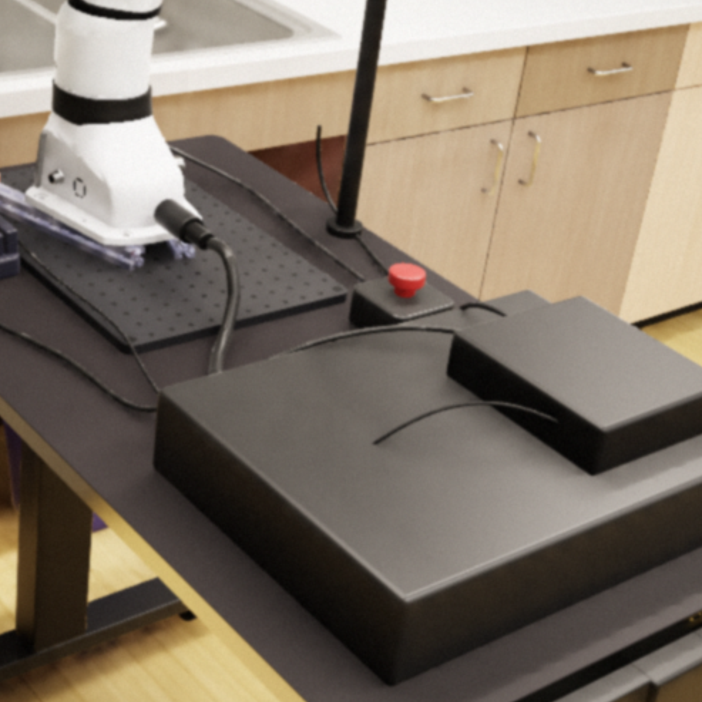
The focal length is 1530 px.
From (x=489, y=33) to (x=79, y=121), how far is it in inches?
44.98

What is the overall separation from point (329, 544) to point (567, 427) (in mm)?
263

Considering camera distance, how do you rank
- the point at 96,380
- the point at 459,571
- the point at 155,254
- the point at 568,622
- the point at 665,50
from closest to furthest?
the point at 459,571
the point at 568,622
the point at 96,380
the point at 155,254
the point at 665,50

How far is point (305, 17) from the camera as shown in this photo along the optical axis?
2.614 meters

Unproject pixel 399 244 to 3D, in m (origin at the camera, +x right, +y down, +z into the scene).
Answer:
(0.091, -0.200, 2.868)

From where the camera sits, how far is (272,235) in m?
1.920

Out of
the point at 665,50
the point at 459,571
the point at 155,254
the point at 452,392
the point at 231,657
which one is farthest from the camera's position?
the point at 665,50

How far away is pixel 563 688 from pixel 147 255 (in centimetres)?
78.5

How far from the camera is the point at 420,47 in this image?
8.595 feet

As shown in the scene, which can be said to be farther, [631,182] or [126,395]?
[631,182]

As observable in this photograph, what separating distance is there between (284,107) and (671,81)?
3.374 feet

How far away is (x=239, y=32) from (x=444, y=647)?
1687 millimetres

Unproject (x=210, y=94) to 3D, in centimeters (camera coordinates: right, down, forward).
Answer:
(-22.3, -40.5, 241.6)

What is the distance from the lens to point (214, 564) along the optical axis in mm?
1319

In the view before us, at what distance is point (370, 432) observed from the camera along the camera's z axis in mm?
1371

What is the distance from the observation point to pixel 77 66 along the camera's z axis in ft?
5.707

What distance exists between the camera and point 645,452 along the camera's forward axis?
1.386m

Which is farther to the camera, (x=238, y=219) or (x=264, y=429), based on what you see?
(x=238, y=219)

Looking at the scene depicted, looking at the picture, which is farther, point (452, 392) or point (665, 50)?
point (665, 50)

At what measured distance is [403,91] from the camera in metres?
2.691

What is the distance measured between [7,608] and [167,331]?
1.021 metres

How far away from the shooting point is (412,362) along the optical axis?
1494mm

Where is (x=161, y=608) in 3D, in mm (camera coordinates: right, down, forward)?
(-297, 404, 2396)
